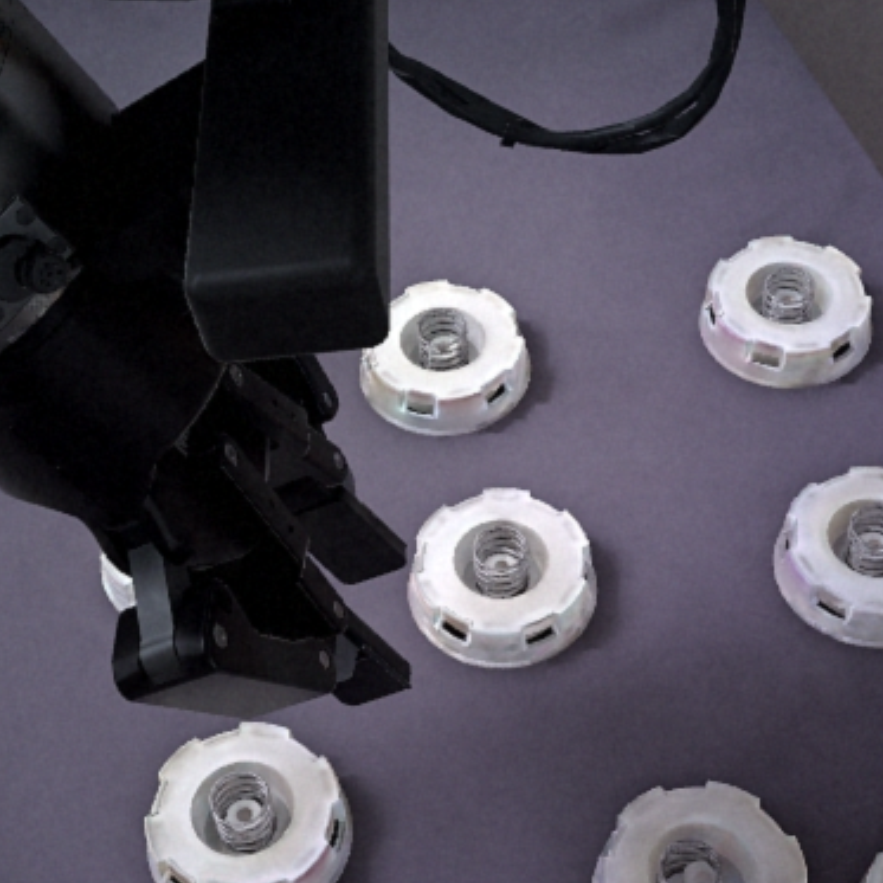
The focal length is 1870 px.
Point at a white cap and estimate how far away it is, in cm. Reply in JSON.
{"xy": [559, 552], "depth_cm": 63.9}
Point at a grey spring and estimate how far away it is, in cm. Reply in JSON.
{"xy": [519, 559], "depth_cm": 62.9}
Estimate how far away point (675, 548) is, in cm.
65.9
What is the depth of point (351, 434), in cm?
70.2
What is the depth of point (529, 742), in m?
0.612
